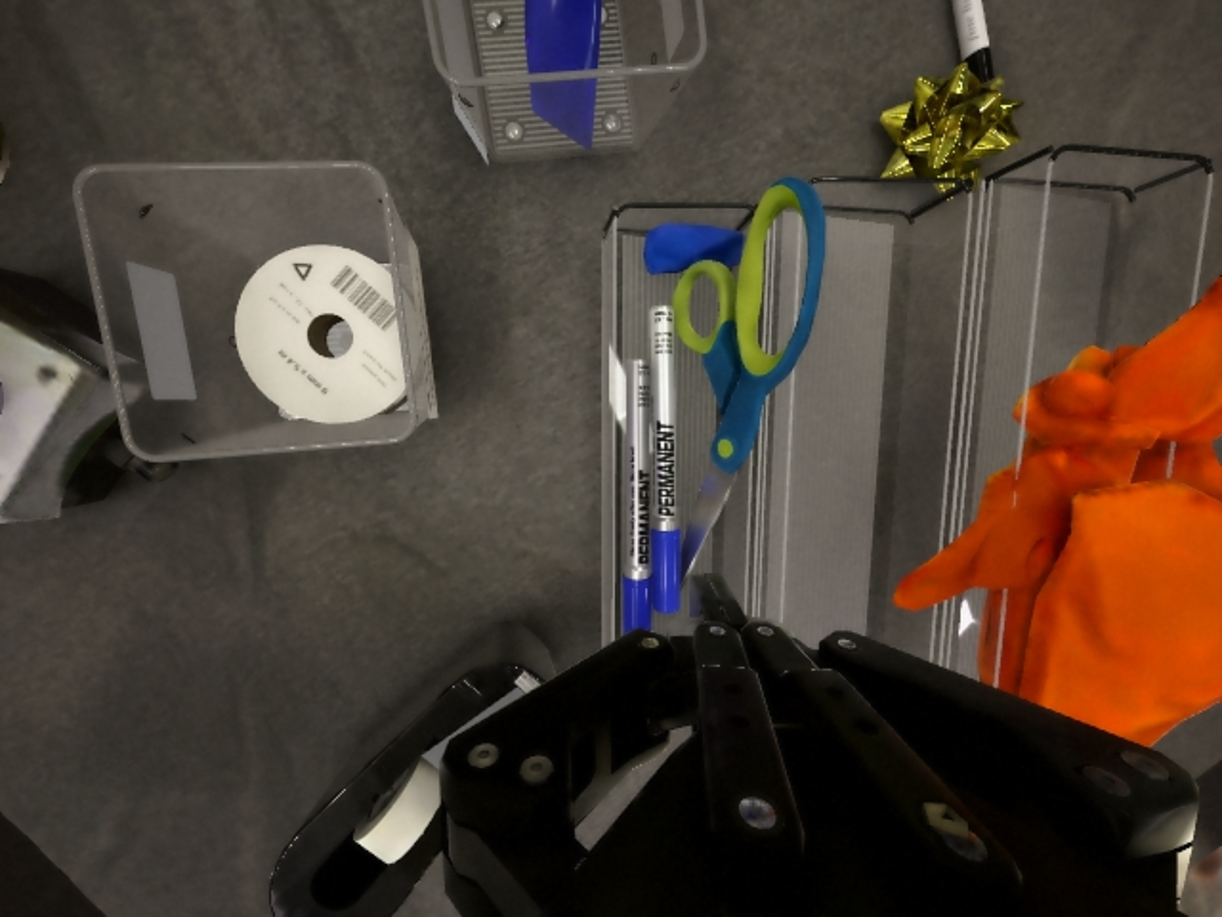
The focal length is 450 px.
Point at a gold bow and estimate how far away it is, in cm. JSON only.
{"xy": [925, 138], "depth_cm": 24.1}
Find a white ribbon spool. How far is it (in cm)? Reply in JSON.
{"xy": [325, 287], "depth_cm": 21.2}
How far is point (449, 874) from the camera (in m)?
0.078
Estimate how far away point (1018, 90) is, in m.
0.268
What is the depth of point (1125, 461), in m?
0.191
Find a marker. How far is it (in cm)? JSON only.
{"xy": [638, 478], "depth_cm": 23.9}
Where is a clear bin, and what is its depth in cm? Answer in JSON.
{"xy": [155, 335], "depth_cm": 17.3}
